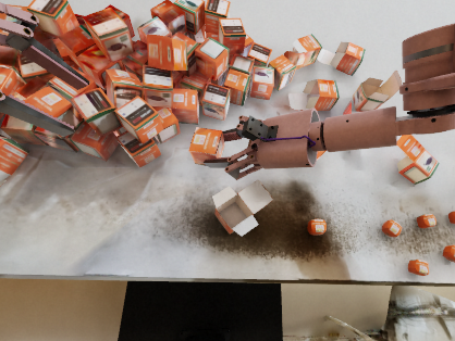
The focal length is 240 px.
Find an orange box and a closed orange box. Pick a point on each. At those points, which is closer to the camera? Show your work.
Orange box: at (211, 137), depth: about 42.6 cm
Closed orange box: at (279, 63), depth: about 56.8 cm
Comparison: 42.6 < 56.8
Closer to the camera: orange box
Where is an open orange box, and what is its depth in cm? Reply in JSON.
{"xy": [3, 152], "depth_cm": 39.9}
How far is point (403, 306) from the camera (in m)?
0.818
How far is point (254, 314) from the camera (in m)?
0.908
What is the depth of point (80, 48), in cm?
42.4
